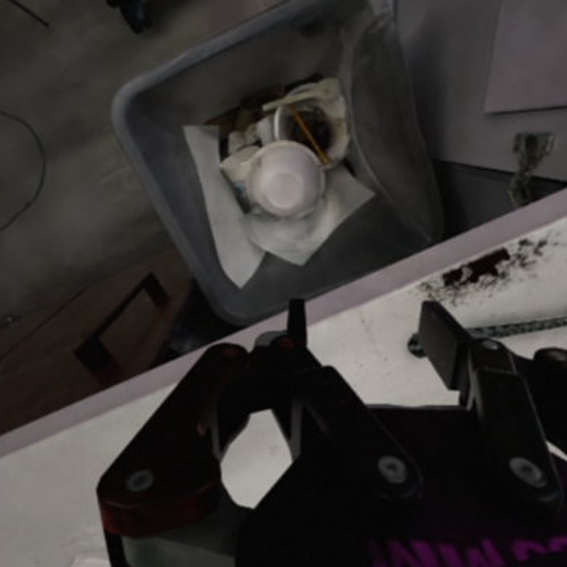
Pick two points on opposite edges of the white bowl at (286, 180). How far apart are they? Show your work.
True span ≈ 13.9 cm
Opposite edges: (269, 211), (303, 144)
Span in pixels = √((303 − 269)² + (211 − 144)²) = 75 px
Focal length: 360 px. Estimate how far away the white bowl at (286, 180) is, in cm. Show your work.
Distance = focal length × true span ÷ span in pixels = 360 × 13.9 ÷ 75 = 66.7 cm
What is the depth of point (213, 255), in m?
0.619
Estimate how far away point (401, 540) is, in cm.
6.3
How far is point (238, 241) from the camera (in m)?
0.677
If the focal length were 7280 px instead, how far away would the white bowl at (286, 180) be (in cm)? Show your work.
Distance = focal length × true span ÷ span in pixels = 7280 × 13.9 ÷ 75 = 1349.2 cm
